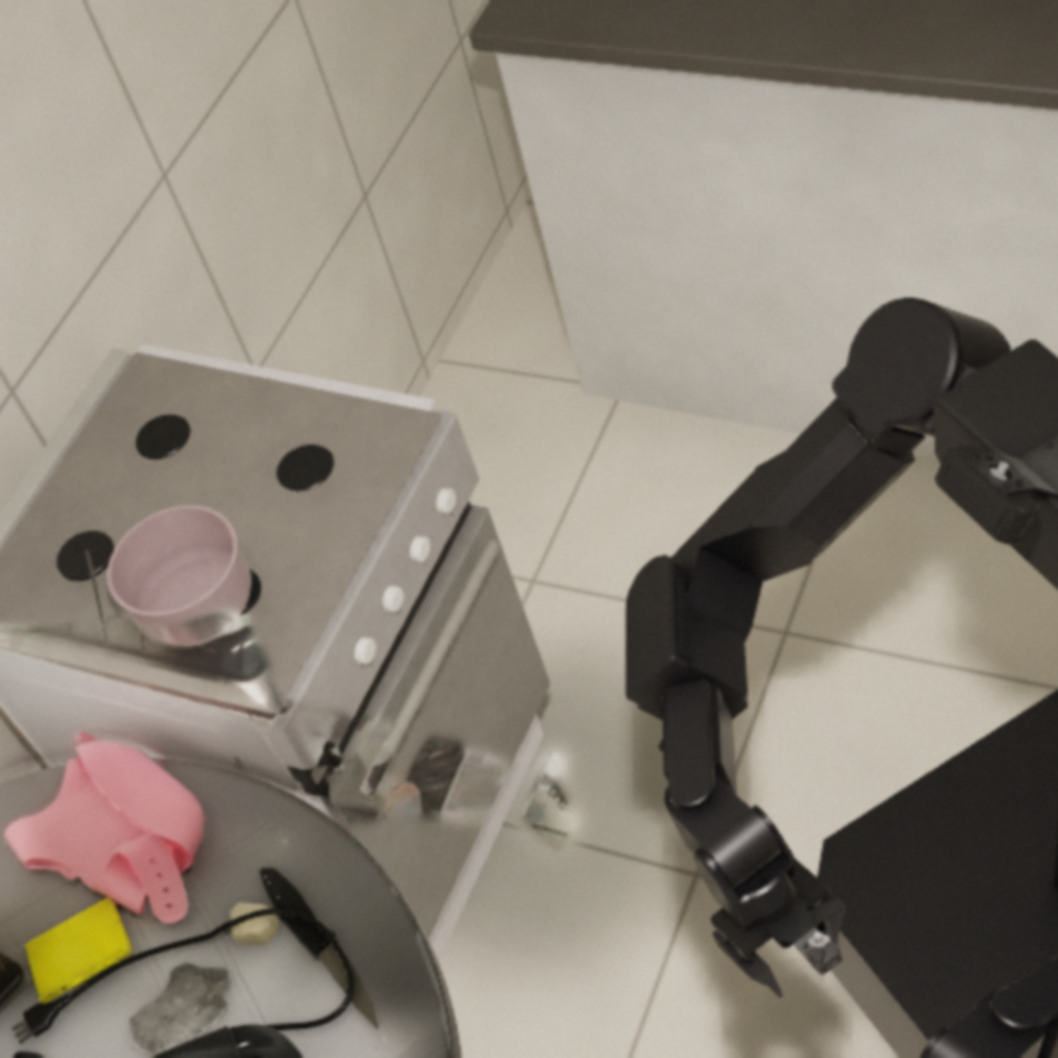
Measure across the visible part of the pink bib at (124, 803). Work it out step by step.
Physical size ≈ 17.8 cm
Endpoints: (90, 887), (146, 753)
Size in pixels = √((146 − 90)² + (887 − 753)²) = 145 px
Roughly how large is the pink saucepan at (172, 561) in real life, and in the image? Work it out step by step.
Physical size ≈ 17.1 cm
Endpoints: (139, 522), (228, 628)
Size in pixels = √((228 − 139)² + (628 − 522)²) = 138 px
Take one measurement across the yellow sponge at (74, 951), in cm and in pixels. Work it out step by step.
Physical size ≈ 11.6 cm
Endpoints: (33, 975), (124, 924)
Size in pixels = √((124 − 33)² + (975 − 924)²) = 104 px
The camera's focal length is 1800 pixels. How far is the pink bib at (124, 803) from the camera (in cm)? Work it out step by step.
Distance = focal length × physical size ÷ size in pixels = 1800 × 17.8 ÷ 145 = 221.0 cm
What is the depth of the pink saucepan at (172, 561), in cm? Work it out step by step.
Distance = focal length × physical size ÷ size in pixels = 1800 × 17.1 ÷ 138 = 223.0 cm
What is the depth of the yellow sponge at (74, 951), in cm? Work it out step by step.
Distance = focal length × physical size ÷ size in pixels = 1800 × 11.6 ÷ 104 = 200.8 cm
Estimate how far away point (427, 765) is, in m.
2.434
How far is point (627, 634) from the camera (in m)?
1.859
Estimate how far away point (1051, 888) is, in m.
2.361
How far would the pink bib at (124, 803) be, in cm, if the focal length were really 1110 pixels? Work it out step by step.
Distance = focal length × physical size ÷ size in pixels = 1110 × 17.8 ÷ 145 = 136.3 cm
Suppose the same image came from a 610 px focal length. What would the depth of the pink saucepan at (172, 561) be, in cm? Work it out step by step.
Distance = focal length × physical size ÷ size in pixels = 610 × 17.1 ÷ 138 = 75.6 cm
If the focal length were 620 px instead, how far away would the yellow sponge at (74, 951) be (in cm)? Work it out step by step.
Distance = focal length × physical size ÷ size in pixels = 620 × 11.6 ÷ 104 = 69.2 cm
